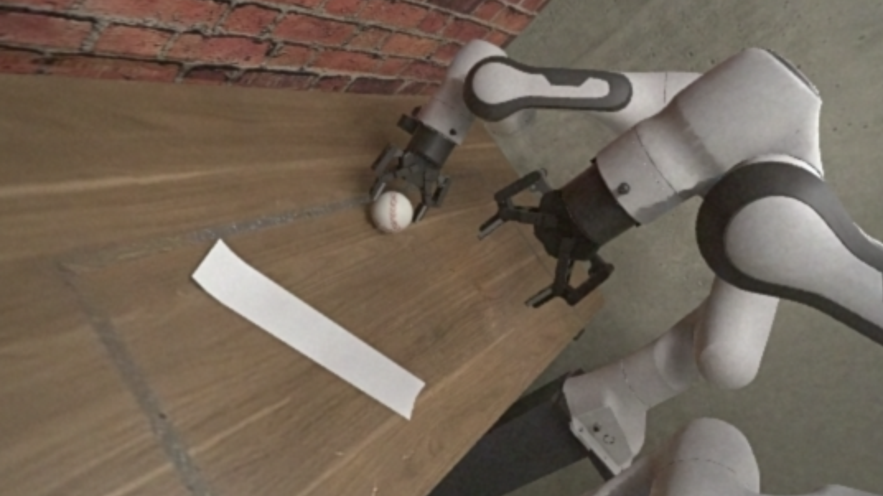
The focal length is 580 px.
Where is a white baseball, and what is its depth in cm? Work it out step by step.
Location: (394, 210)
Opposite edges: (371, 211), (411, 211)
Apparent size = 411 - 371 = 40 px
Real size ≈ 7.2 cm
Depth = focal length · real size / apparent size = 580 · 7.2 / 40 = 104.4 cm
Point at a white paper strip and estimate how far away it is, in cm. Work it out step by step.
Location: (241, 290)
Opposite edges: (204, 259), (413, 406)
Apparent size = √((413 - 204)² + (406 - 259)²) = 256 px
Real size ≈ 36.2 cm
Depth = focal length · real size / apparent size = 580 · 36.2 / 256 = 82.0 cm
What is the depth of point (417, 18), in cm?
116.1
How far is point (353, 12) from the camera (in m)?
1.011
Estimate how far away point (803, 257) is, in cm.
41.2
